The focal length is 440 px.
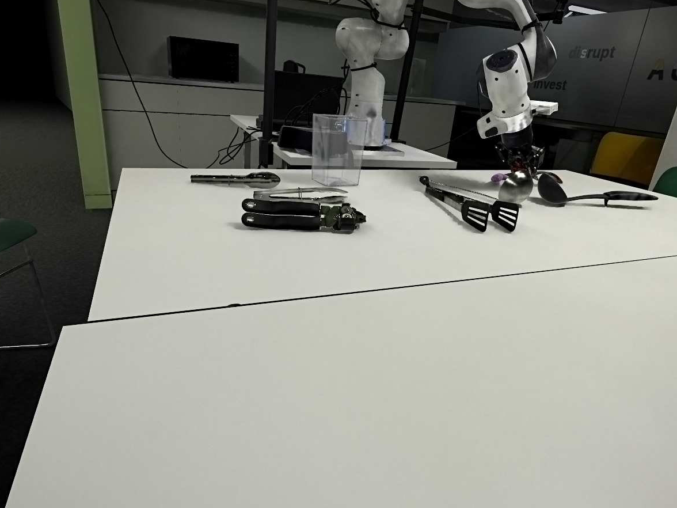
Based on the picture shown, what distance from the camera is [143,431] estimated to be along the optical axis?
0.308m

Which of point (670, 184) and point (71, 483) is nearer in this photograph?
point (71, 483)

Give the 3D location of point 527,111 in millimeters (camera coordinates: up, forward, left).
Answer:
(344, 1045, -457)

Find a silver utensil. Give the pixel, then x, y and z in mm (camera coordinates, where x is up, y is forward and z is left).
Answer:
(265, 195), at (118, 881, 148)

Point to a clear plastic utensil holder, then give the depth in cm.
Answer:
(345,159), 104.9 cm

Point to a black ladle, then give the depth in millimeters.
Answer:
(551, 193), 1049 millimeters

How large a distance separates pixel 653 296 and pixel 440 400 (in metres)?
0.426

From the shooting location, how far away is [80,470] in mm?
275

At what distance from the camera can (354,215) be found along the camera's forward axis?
2.492ft

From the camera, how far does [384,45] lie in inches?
54.47

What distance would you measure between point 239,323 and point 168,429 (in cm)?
14.8

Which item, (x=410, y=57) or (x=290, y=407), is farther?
(x=410, y=57)

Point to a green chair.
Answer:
(0,233)

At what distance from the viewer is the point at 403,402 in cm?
35.7

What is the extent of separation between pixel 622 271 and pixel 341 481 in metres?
0.608

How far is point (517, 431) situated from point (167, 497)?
0.830ft

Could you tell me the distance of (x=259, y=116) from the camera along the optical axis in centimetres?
226.7

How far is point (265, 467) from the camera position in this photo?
288mm

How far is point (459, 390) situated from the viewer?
0.378m

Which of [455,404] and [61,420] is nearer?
[61,420]

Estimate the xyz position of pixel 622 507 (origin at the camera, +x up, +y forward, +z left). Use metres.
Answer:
(-0.164, 0.281, -0.184)
